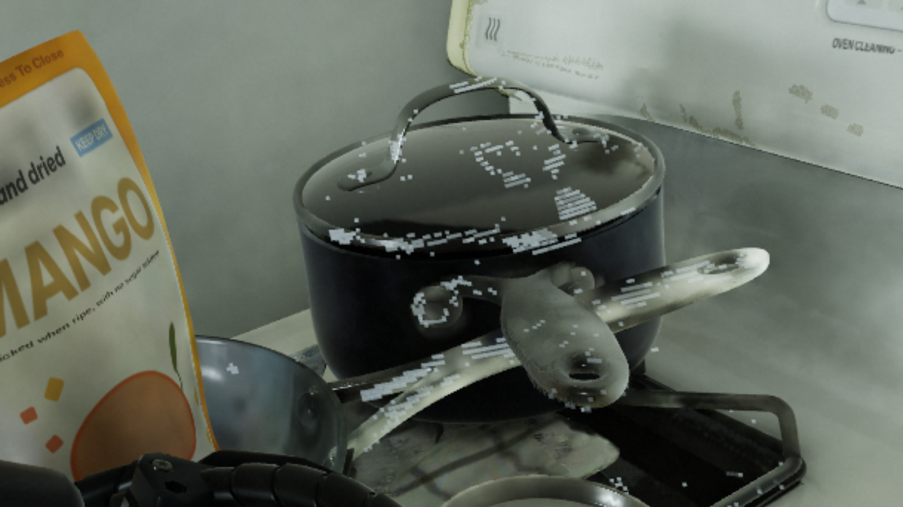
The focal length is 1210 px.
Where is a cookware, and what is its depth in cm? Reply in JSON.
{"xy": [352, 196], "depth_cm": 52.2}
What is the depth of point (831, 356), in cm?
58.0
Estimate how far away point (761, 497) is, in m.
0.511
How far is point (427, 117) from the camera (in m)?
0.756
